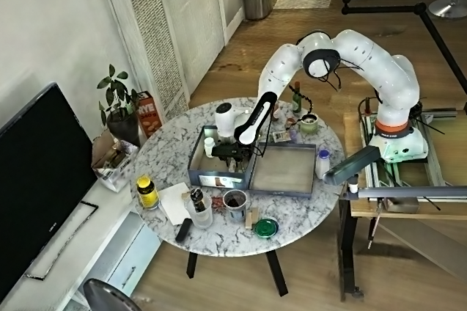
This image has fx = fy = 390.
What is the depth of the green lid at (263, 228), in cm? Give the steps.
Actual size ≈ 8.9 cm
Opposite edges: (254, 228), (276, 228)
Size in pixels = 276 - 254 = 22 px
Depth = focal length * actual size / size in pixels = 390 * 8.9 / 22 = 157.8 cm
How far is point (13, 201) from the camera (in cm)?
175.5
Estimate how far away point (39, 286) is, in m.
1.846
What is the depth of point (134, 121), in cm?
219.9
